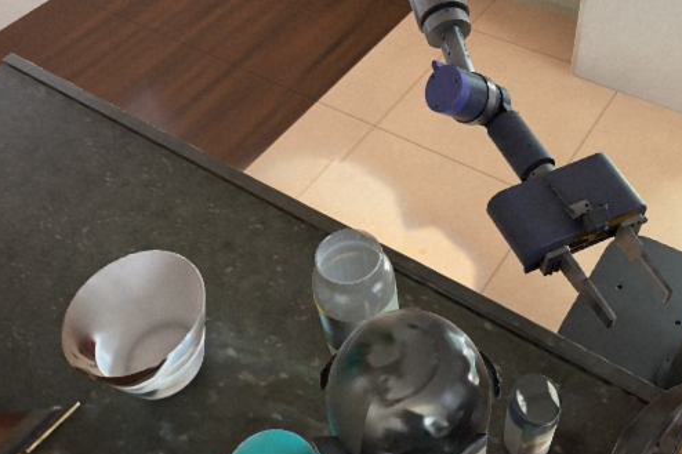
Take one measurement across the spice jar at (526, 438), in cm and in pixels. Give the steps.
Actual size: about 4.8 cm
Edges: (504, 431), (549, 446)
Size in pixels = sqrt((549 - 504)^2 + (446 - 431)^2) = 47 px
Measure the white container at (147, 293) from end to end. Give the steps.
Actual size: about 16.0 cm
Edges: (62, 322), (204, 326)
Size in pixels = sqrt((204 - 62)^2 + (326 - 322)^2) = 142 px
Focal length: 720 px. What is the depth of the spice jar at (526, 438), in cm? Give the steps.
Depth = focal length * actual size / size in pixels = 720 * 4.8 / 47 = 73.5 cm
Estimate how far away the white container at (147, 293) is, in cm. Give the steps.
Depth = focal length * actual size / size in pixels = 720 * 16.0 / 142 = 81.1 cm
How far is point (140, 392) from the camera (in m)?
0.814
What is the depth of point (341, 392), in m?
0.500
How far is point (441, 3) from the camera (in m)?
0.932
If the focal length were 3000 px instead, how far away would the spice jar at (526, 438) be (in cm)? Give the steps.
Depth = focal length * actual size / size in pixels = 3000 * 4.8 / 47 = 306.4 cm
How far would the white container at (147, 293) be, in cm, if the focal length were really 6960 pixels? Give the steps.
Depth = focal length * actual size / size in pixels = 6960 * 16.0 / 142 = 784.2 cm
